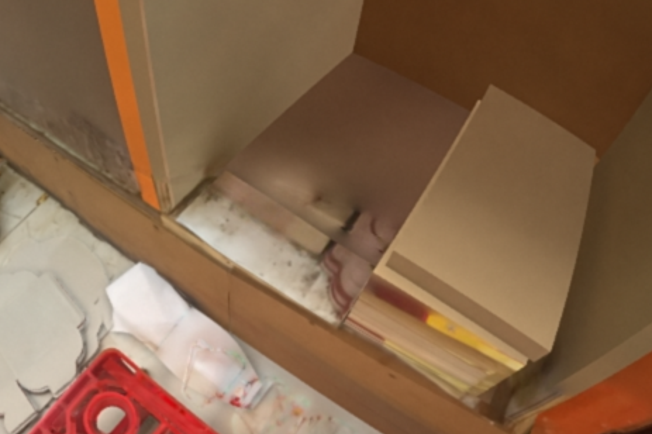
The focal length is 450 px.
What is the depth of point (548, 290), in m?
0.30
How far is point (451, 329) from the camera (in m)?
0.32
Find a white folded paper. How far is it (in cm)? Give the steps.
Location: (142, 296)
Edge pixels: (163, 362), (203, 315)
Apparent size = sqrt((203 - 163)^2 + (362 - 315)^2) = 62 px
True size ≈ 8.0 cm
Depth = focal length * true size / apparent size = 450 * 8.0 / 62 = 58.1 cm
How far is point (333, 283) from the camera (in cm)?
41.2
